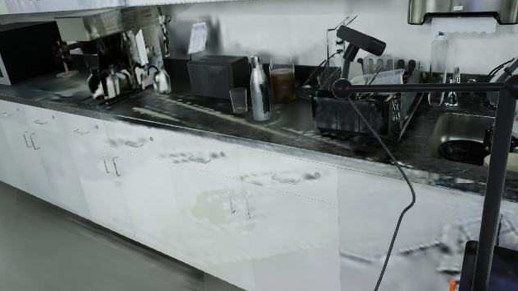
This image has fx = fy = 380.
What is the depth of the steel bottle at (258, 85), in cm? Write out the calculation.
True size ~ 26.0 cm
Edges: (256, 54), (262, 120)
Size in the image = sqrt((262 - 256)**2 + (120 - 54)**2) = 66 px
Depth = focal length * true size / size in the image = 380 * 26.0 / 66 = 149.7 cm
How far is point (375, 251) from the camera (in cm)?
125.6
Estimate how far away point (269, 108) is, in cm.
151.2
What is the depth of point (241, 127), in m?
1.479
